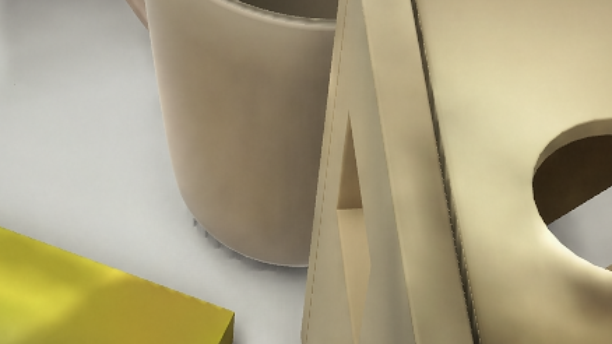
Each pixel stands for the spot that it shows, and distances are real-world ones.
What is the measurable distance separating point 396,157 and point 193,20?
96 millimetres

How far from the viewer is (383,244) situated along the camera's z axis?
0.914 ft

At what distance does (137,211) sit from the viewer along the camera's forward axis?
0.44 metres

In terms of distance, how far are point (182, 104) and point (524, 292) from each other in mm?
143

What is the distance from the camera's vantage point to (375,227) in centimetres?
28.8

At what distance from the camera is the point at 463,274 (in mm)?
268

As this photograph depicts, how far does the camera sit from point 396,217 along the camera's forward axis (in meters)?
0.27

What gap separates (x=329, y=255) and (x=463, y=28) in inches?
2.88

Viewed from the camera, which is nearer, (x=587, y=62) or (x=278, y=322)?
(x=587, y=62)

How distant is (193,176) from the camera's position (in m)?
0.41

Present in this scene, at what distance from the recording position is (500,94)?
0.29 meters

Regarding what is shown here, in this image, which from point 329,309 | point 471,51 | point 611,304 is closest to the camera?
point 611,304

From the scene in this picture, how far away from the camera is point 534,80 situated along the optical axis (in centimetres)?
29.4

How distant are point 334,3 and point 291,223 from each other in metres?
0.07

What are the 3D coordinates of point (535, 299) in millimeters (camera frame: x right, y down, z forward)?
(37, 20, 263)

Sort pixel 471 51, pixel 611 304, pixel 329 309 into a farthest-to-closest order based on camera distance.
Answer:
pixel 329 309, pixel 471 51, pixel 611 304

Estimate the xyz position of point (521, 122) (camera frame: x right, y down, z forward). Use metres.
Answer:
(0.037, -0.009, 0.288)

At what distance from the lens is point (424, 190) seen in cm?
27.0

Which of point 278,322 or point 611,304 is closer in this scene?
point 611,304

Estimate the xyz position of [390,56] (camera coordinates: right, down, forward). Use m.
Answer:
(0.015, -0.020, 0.288)

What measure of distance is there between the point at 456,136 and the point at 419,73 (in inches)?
0.50

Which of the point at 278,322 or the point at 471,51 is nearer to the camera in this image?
the point at 471,51

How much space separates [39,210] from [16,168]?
1.6 cm
